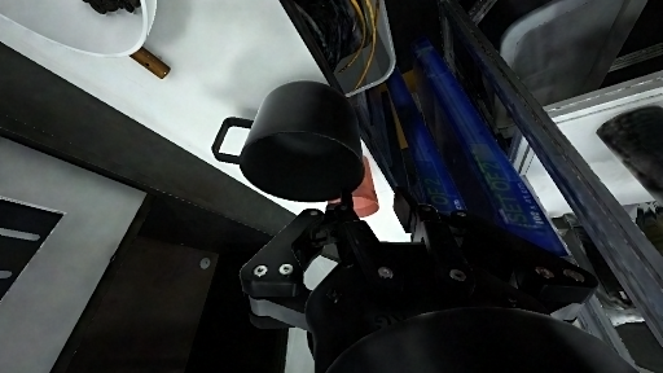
Question: Tell me which of pixel (257, 158) and pixel (614, 178) sits nearer to the lens.
[1] pixel (614, 178) [2] pixel (257, 158)
Answer: 2

Question: Any idea how far pixel (295, 21) is from the brown wooden spoon seen at (159, 71)?
[1] 14 centimetres [2] 7 centimetres
Answer: 1

Question: Compute the depth of the brown wooden spoon seen at (159, 71) in camera coordinates.
[1] 10 centimetres [2] 19 centimetres [3] 28 centimetres [4] 14 centimetres
Answer: 2

Question: Which is more close to camera, pixel (295, 21) or pixel (417, 18)?
[1] pixel (295, 21) [2] pixel (417, 18)
Answer: 1

Question: what depth is pixel (36, 102) at
[1] 40 centimetres [2] 20 centimetres
Answer: 2

Question: Can you tell how far pixel (156, 48) is from the camera?
[1] 36 centimetres [2] 19 centimetres [3] 10 centimetres
Answer: 2

